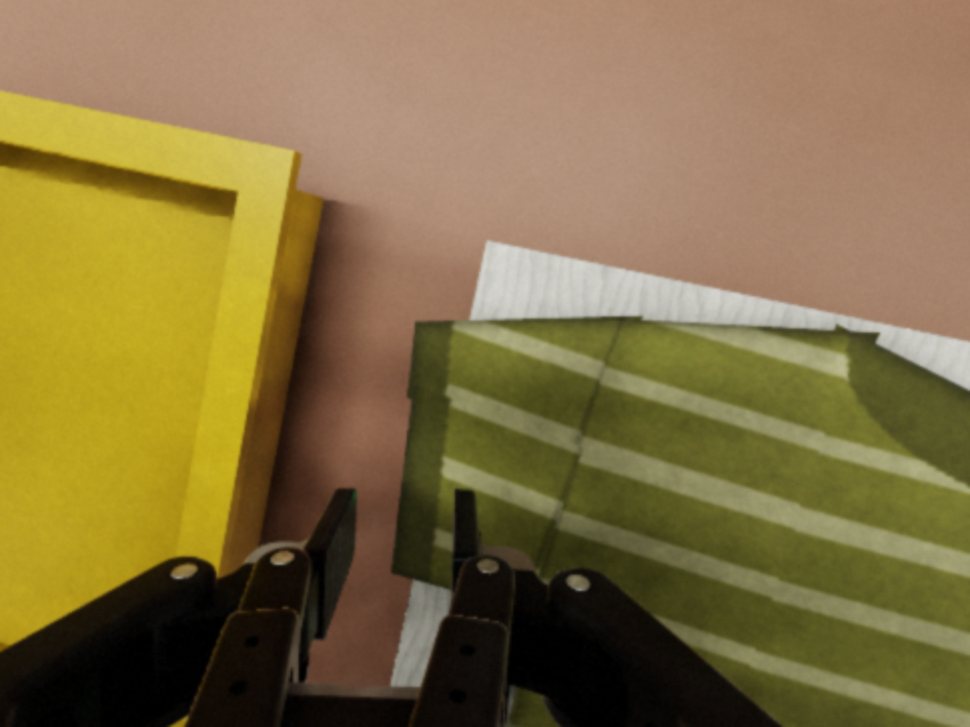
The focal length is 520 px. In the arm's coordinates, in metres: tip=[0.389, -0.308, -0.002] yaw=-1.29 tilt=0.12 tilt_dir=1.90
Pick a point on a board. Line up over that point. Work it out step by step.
Board: at (510, 285)
Going straight down, the gripper lands at: (424, 476)
Error right in the image ≈ 0.028 m
Error up in the image ≈ 0.071 m
Image right, in the arm's axes = (cos(yaw), sin(yaw)) = (cos(-1.29), sin(-1.29)) = (0.277, -0.961)
Image up, in the arm's axes = (-sin(yaw), cos(yaw)) = (0.961, 0.277)
Move = error right · image right + error up · image up = 0.028 · (0.277, -0.961) + 0.071 · (0.961, 0.277) = (0.076, -0.007) m
New position = tip + move = (0.389, -0.308) + (0.076, -0.007) = (0.465, -0.315) m
Distance to move = √(0.076² + (-0.007)²) = 0.076 m
Lined up already (within 0.02 m)? 0.076 ≥ 0.02, so no
